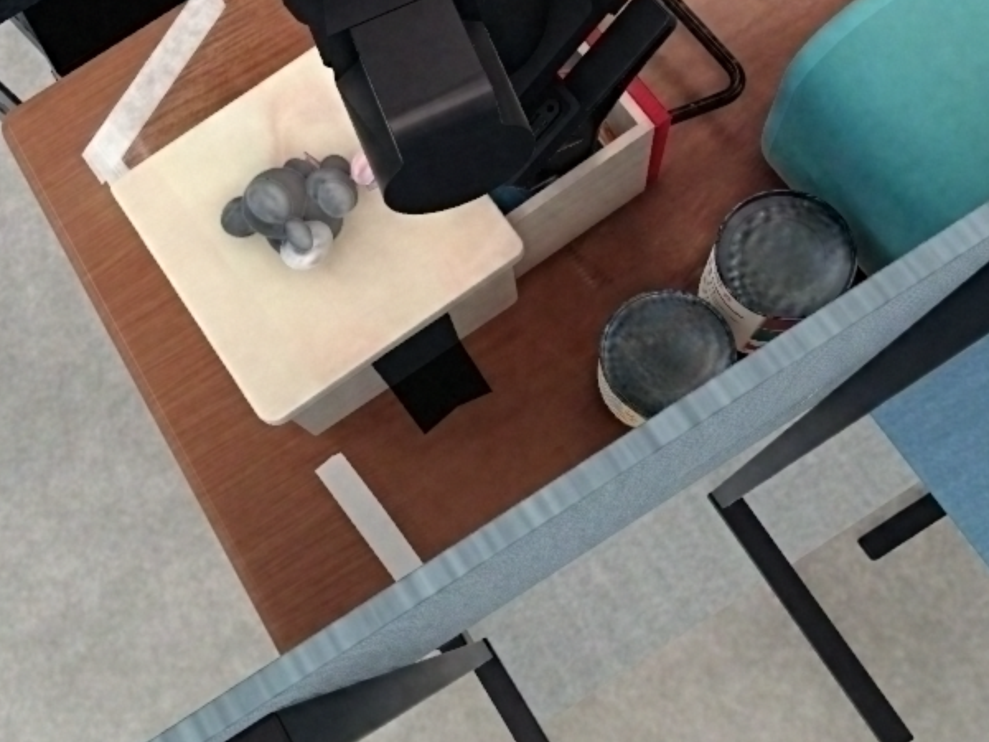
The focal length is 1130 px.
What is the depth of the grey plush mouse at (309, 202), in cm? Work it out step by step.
Actual size ≈ 4.5 cm
Endpoints: (264, 169), (342, 226)
Size in pixels = √((342 - 264)² + (226 - 169)²) = 97 px
Distance = focal length × actual size / size in pixels = 1130 × 4.5 / 97 = 52.4 cm
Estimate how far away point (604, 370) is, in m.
0.553
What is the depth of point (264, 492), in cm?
61.6
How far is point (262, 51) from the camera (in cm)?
69.4
